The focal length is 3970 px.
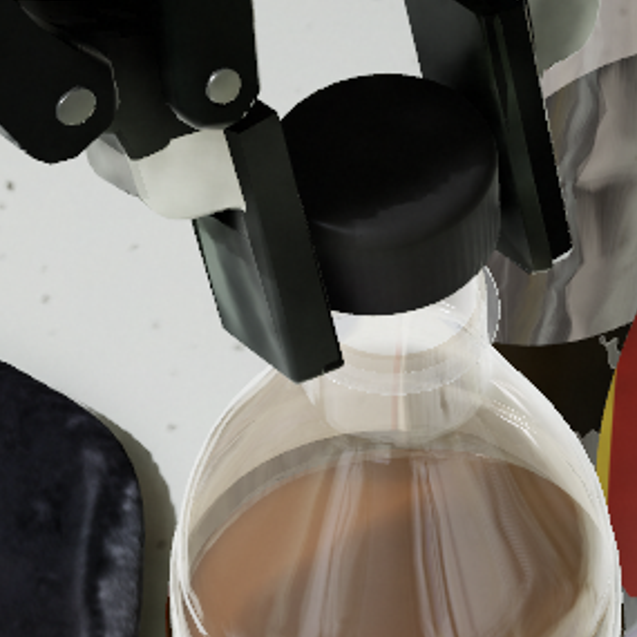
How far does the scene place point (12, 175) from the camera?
0.791 metres

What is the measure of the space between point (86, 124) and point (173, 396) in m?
0.294

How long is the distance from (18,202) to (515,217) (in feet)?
0.989

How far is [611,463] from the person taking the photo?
2.116ft

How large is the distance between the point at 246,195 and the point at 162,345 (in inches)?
11.19

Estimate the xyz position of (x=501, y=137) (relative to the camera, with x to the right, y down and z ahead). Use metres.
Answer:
(0.023, -0.022, 0.490)

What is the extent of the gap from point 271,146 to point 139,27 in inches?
0.89

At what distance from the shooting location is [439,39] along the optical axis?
1.626ft

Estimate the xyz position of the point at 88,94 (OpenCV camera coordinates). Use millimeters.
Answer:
(-26, -26, 455)

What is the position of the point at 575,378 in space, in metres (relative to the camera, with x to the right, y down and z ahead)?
(0.041, 0.010, 0.632)

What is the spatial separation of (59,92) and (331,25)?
367 mm

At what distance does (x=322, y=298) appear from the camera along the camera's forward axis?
1.591ft

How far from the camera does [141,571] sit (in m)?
0.710

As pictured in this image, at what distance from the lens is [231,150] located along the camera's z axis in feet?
1.552

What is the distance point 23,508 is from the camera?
71.5 cm

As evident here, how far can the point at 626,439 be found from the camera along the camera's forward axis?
64.3cm

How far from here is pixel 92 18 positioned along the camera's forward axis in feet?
1.529
